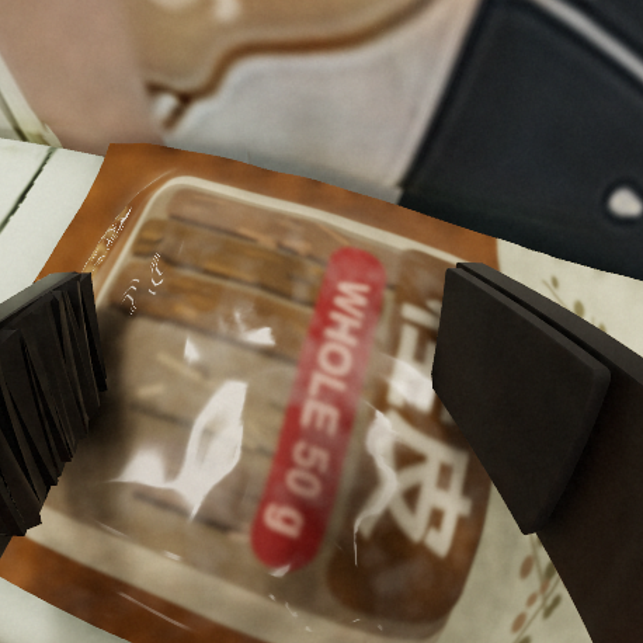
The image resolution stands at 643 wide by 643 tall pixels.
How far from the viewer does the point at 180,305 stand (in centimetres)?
8.7

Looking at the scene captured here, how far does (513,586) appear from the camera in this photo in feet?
0.278

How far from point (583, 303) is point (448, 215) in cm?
5.2

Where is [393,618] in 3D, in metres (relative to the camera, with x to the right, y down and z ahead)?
(0.019, 0.061, 0.071)

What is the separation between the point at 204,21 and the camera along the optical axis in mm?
79

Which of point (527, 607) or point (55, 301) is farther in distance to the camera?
point (527, 607)

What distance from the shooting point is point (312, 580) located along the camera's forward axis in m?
0.072

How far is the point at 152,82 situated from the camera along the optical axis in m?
0.098

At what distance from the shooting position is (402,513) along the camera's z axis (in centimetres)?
7.9

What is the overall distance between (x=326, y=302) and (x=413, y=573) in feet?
0.208

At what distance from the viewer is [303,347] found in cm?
8.8

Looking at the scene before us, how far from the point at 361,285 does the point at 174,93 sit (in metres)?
0.078

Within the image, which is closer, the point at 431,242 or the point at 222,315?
the point at 222,315

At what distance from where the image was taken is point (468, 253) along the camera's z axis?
11.7cm

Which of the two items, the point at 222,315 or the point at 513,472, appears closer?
the point at 513,472

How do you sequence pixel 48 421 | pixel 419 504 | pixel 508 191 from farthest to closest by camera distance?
1. pixel 508 191
2. pixel 419 504
3. pixel 48 421

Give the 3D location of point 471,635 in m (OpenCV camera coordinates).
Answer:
(0.042, 0.076, 0.078)

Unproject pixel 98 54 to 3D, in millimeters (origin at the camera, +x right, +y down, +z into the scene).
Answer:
(-57, -76, 85)

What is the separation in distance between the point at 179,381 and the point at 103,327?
0.074ft

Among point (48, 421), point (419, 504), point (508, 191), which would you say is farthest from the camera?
point (508, 191)

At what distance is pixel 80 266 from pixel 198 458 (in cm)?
7.0

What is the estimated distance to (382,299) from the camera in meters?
0.096
